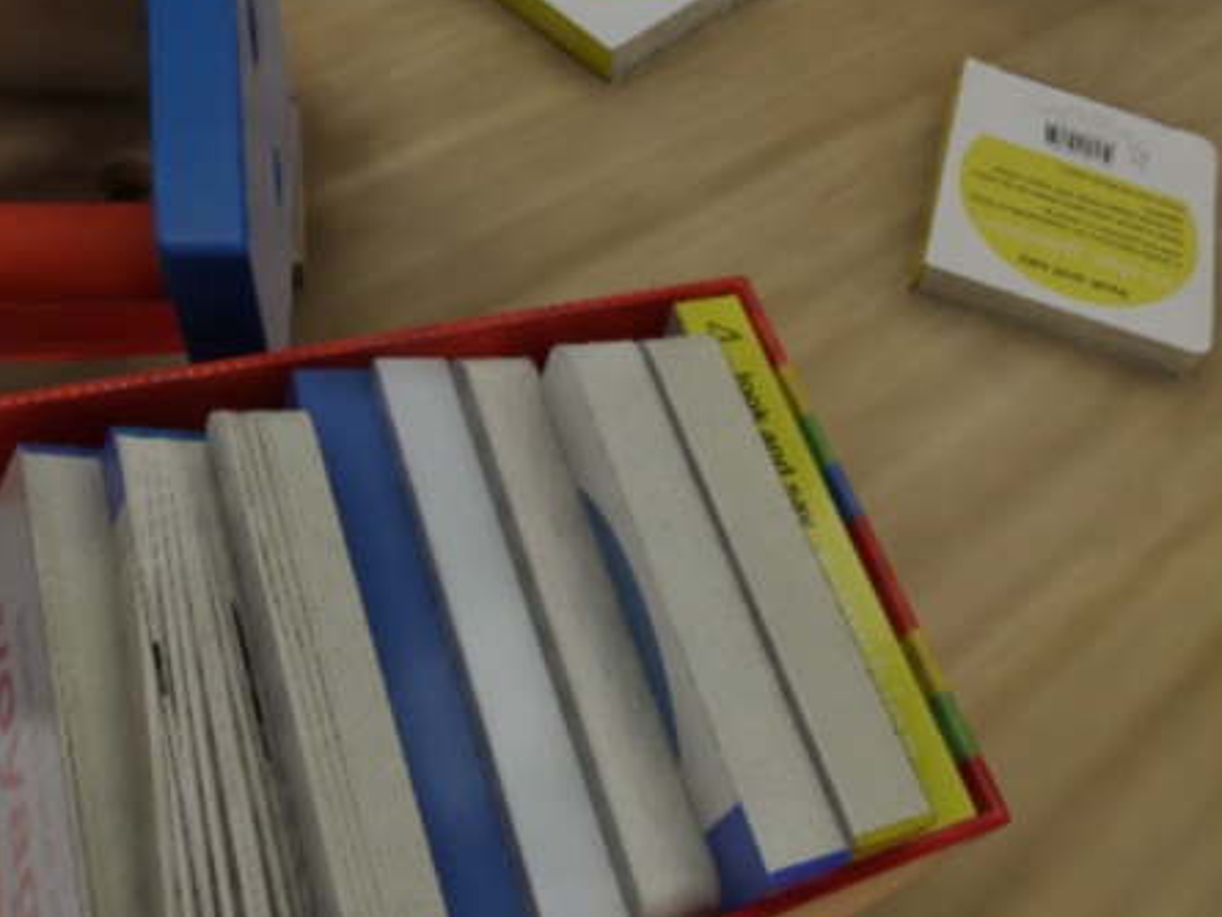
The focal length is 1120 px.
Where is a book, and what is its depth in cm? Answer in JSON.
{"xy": [898, 813], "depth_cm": 15.0}
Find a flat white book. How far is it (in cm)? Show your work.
Location: (1014, 202)
Endpoints: (933, 172), (1213, 265)
Span in pixels = √((1213 - 933)² + (265 - 172)²) = 295 px
Physical span ≈ 9.3 cm
Depth = focal length · physical span / span in pixels = 1120 · 9.3 / 295 = 35.3 cm
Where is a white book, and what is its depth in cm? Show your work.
Location: (546, 794)
Endpoints: (457, 673), (541, 649)
Span in pixels = √((541 - 457)² + (673 - 649)²) = 87 px
Physical span ≈ 1.3 cm
Depth = focal length · physical span / span in pixels = 1120 · 1.3 / 87 = 16.7 cm
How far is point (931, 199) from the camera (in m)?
0.35
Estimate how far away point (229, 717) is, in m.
0.15
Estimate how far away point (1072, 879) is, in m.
0.26
